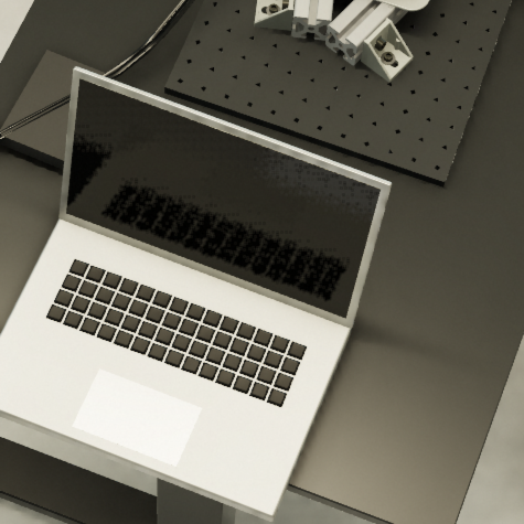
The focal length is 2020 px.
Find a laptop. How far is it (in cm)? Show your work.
Pixel: (154, 357)
Edge pixels: (116, 462), (239, 126)
Size in pixels = sqrt((239 - 116)^2 + (462 - 126)^2) = 358 px
True size ≈ 33.6 cm
Distance from the camera = focal length * true size / size in pixels = 2020 * 33.6 / 358 = 189.6 cm
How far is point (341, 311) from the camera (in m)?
1.95
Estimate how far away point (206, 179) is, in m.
1.89
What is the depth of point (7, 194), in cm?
202.0
